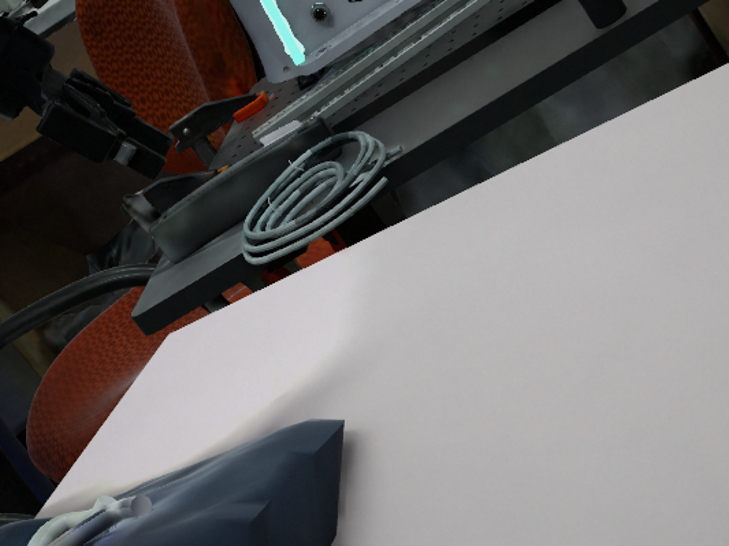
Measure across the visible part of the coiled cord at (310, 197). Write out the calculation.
Real size ≈ 14.1 cm
Opposite edges: (243, 254), (380, 140)
Size in pixels = √((380 − 243)² + (254 − 140)²) = 178 px
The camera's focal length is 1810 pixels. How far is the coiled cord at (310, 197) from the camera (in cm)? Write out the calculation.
Distance from the camera = focal length × real size / size in pixels = 1810 × 14.1 / 178 = 143.4 cm
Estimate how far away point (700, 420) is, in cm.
66.3
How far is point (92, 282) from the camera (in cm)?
207.1
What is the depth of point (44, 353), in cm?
343.0
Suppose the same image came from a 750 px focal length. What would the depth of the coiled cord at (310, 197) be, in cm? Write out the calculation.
Distance from the camera = focal length × real size / size in pixels = 750 × 14.1 / 178 = 59.4 cm
